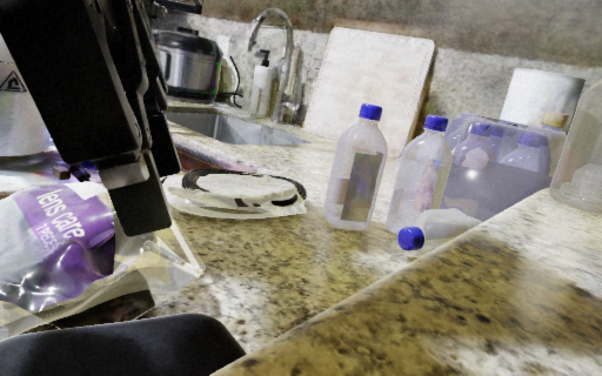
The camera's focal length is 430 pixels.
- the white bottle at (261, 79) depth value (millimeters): 1554
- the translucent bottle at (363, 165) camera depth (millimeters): 598
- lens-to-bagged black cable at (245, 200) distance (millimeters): 585
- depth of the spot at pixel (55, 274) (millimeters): 314
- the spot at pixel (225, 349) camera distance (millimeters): 238
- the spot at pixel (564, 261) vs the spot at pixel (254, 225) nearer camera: spot at pixel (564, 261)
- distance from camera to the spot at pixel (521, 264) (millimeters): 288
